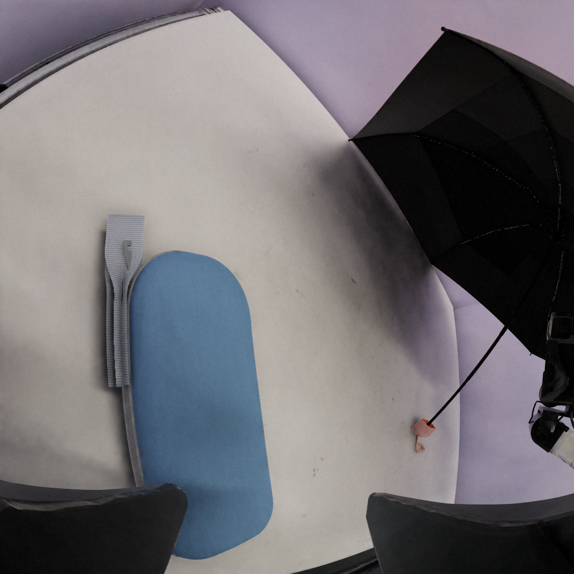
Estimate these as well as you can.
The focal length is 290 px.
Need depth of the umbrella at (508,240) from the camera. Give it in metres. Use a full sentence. The photo places the umbrella at (508,240) at a depth of 0.579 m.
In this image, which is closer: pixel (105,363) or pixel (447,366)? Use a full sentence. Weighing pixel (105,363) against pixel (447,366) for camera distance, the nearer is pixel (105,363).
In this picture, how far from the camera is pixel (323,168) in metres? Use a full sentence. The distance between the camera and pixel (323,168) comes out to 0.405 m.
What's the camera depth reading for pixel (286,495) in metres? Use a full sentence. Pixel (286,495) appears at a camera distance of 0.201 m.
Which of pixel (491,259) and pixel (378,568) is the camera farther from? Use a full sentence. Checking pixel (491,259) against pixel (378,568), the farther from the camera turns out to be pixel (491,259).
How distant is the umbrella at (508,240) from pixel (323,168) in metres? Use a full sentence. The straight-line distance between pixel (323,168) and the umbrella at (508,240) is 0.536 m.
